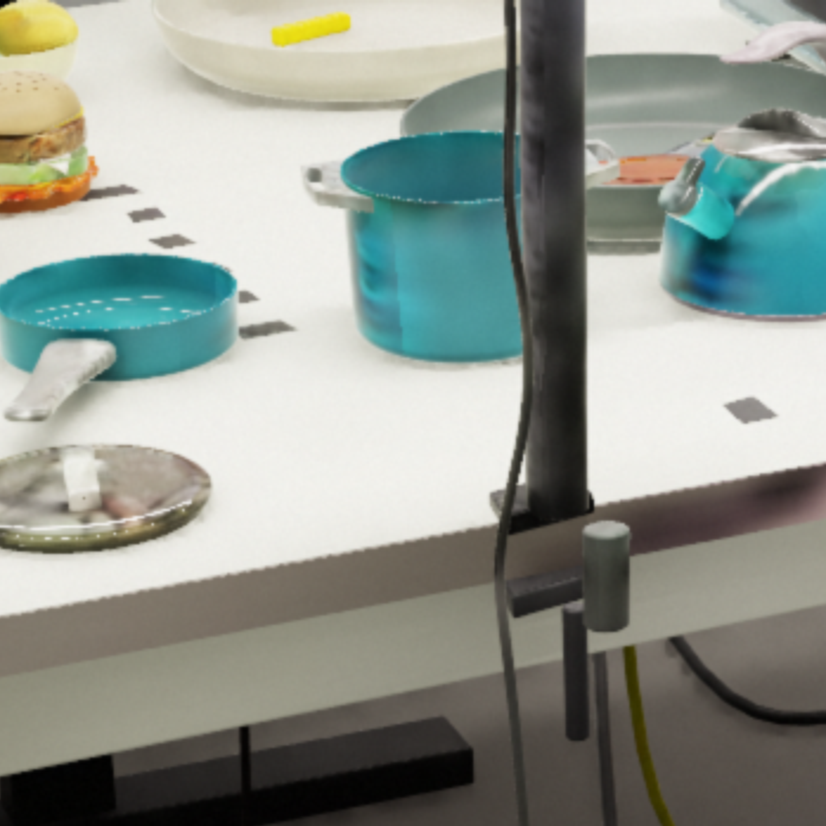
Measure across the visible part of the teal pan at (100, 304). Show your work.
Actual span ≈ 11.8 cm
Edge pixels: (2, 356), (233, 277)
Span in pixels = sqrt((233 - 2)^2 + (356 - 277)^2) = 244 px
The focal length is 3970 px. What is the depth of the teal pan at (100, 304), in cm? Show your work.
Distance from the camera = focal length * actual span / span in pixels = 3970 * 11.8 / 244 = 192.0 cm
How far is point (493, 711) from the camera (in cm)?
331.7
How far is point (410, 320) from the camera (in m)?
1.818
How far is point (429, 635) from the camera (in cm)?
167.6
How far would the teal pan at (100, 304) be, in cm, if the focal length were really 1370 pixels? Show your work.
Distance from the camera = focal length * actual span / span in pixels = 1370 * 11.8 / 244 = 66.3 cm
